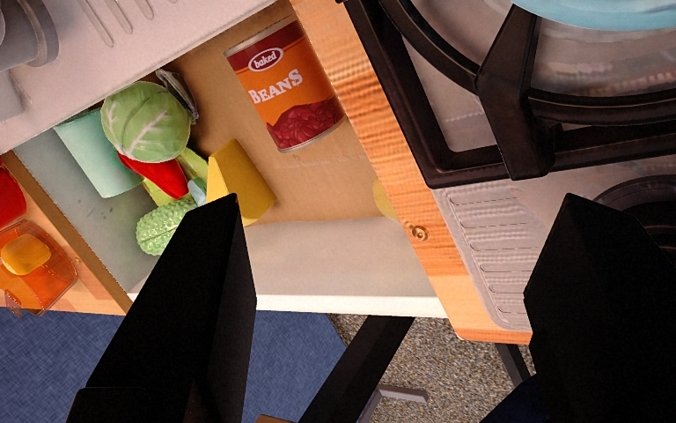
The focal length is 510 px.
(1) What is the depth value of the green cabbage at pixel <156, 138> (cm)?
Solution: I'd estimate 35.4 cm.
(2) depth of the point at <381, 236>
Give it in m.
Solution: About 0.317 m from the camera.
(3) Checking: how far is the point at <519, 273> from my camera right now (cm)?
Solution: Close to 17.4 cm.
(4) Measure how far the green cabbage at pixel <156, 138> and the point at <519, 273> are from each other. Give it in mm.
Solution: Close to 269 mm.
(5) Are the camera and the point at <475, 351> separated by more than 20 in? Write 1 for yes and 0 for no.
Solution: 1
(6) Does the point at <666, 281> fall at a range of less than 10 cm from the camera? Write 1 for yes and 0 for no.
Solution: 1
